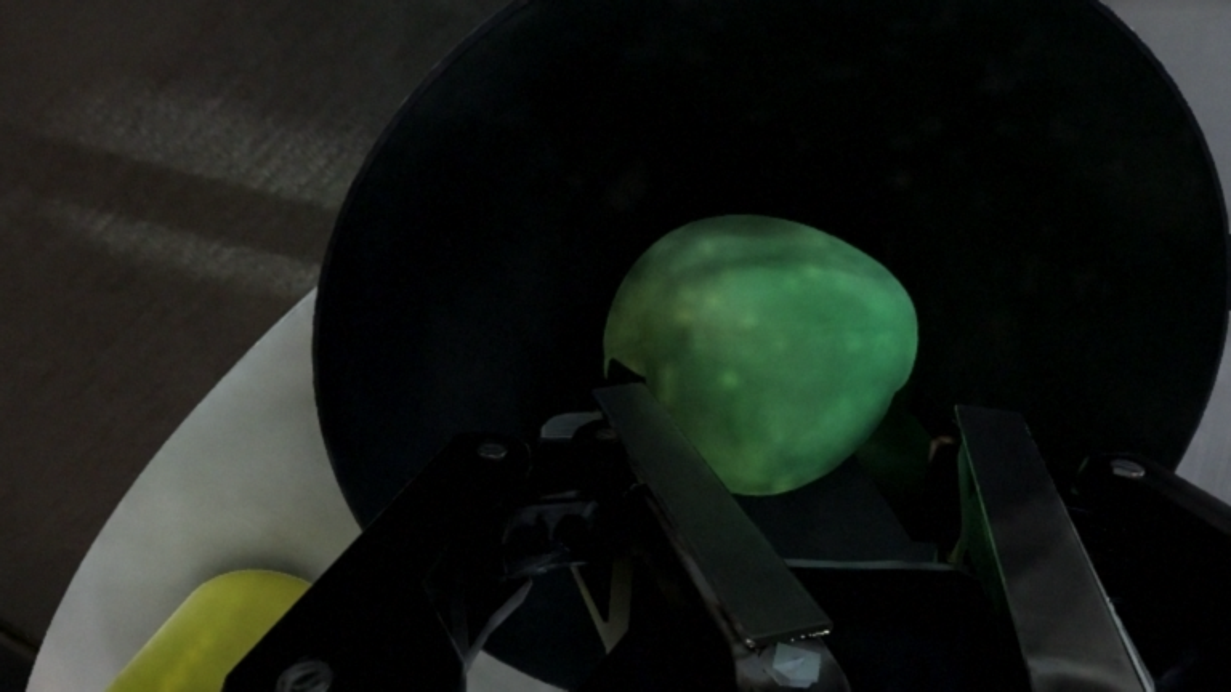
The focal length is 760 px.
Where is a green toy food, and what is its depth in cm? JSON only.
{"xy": [746, 295], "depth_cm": 13.5}
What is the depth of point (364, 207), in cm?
12.9
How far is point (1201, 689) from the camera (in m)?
0.109
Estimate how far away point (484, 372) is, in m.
0.194
